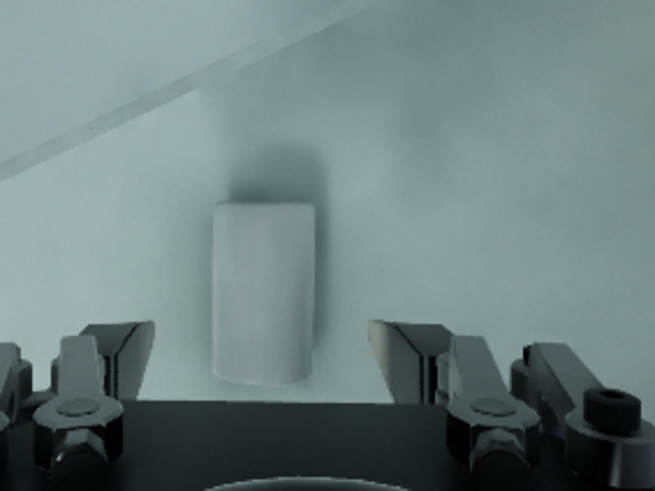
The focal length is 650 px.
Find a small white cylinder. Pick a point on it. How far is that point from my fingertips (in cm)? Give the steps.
Where the fingertips would meet: at (261, 329), depth: about 19.2 cm
Small white cylinder: at (260, 318), depth: about 22.0 cm
Forward = object depth - fingertip depth = 22.0 - 19.2 = 2.8 cm
Right of the fingertips: about 0.1 cm
Down from the fingertips: about 0.4 cm
Total distance = sqrt(forward^2 + right^2 + down^2) = sqrt(2.8^2 + 0.1^2 + 0.4^2) = 2.8 cm
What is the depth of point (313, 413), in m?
0.097
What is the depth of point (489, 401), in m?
0.083
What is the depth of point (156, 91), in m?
0.141
